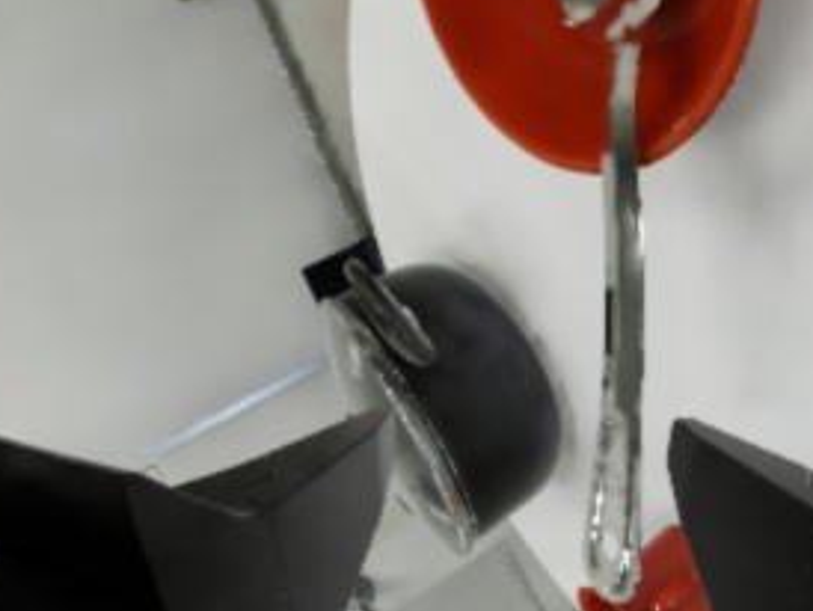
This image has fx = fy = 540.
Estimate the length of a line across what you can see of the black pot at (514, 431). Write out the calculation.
Real span: about 21.2 cm
Edges: (400, 267), (536, 497)
Span in the image = sqrt((536 - 400)^2 + (497 - 267)^2) = 267 px
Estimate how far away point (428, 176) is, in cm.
42.9
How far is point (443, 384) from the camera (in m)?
0.359
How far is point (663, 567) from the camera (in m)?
0.305
